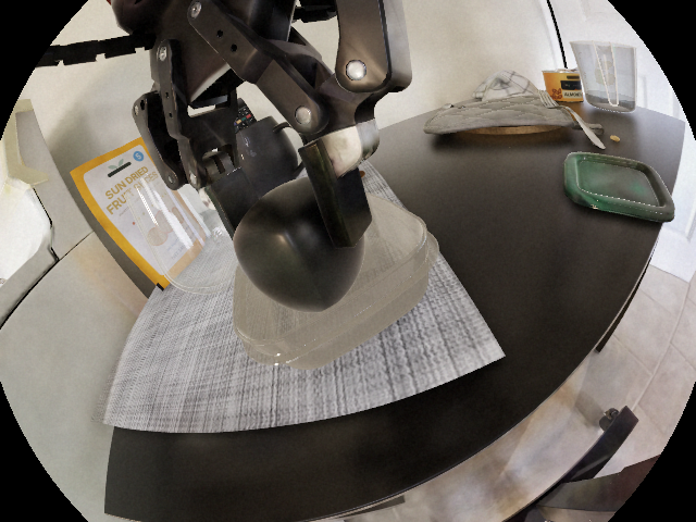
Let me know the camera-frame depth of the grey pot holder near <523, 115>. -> Roughly 213 mm from the viewpoint.
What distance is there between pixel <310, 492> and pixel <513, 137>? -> roughly 336 mm
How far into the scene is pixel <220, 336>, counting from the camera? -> Estimated at 144 mm.
